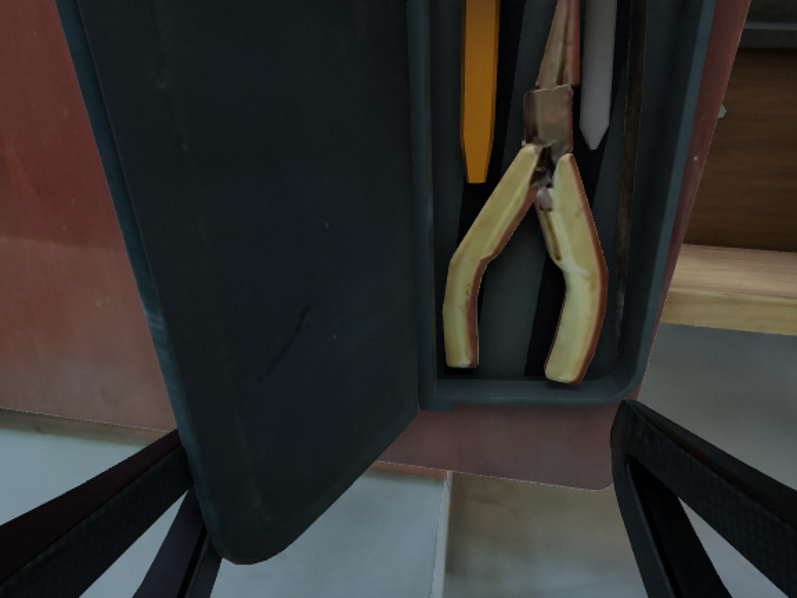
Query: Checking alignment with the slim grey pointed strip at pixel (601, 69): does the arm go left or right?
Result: right
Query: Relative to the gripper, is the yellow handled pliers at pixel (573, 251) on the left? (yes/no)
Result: no
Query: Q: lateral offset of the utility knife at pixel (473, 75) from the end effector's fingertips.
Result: 15 mm right
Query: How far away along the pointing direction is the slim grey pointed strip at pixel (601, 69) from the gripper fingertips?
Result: 70 mm
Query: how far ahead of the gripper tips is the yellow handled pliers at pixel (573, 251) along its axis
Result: 55 mm
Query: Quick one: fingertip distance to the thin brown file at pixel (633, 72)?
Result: 119 mm
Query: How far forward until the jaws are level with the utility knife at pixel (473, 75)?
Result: 69 mm
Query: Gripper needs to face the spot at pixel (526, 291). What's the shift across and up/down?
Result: 39 mm right / 3 mm up
